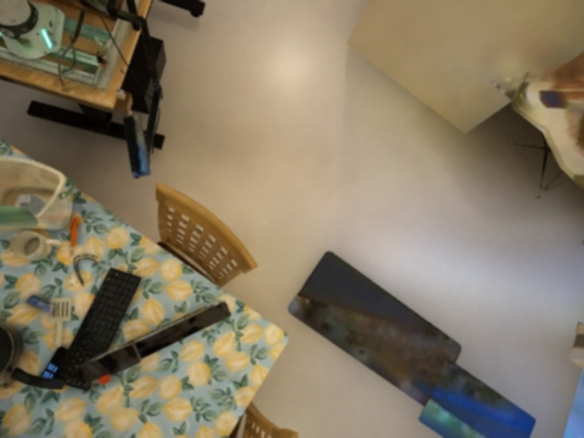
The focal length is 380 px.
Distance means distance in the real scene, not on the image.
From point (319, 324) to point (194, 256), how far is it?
94.3cm

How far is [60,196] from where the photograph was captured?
120.4 cm

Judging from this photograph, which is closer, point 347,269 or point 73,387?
point 73,387

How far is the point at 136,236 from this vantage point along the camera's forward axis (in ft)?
4.663

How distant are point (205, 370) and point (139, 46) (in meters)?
1.677

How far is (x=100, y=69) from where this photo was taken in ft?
4.645

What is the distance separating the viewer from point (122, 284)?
1.358 meters

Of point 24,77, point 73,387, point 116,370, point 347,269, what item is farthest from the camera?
point 347,269

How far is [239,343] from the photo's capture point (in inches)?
55.55

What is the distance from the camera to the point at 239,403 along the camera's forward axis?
1364 mm

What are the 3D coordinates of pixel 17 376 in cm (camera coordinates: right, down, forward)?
(-80.5, 46.4, 117.4)

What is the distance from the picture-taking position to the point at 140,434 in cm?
128.0

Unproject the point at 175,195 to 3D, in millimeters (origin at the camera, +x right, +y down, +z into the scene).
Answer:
(-385, -78, 1290)

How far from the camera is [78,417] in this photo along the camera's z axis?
125.6 cm

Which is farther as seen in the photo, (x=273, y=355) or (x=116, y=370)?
(x=273, y=355)

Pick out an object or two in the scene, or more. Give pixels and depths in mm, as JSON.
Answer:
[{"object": "mug", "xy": [27, 240], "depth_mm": 1329}, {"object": "chair", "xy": [174, 201], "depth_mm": 1317}]

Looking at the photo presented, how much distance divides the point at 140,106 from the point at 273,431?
1.727 metres

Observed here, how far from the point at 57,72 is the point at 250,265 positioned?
0.950 meters
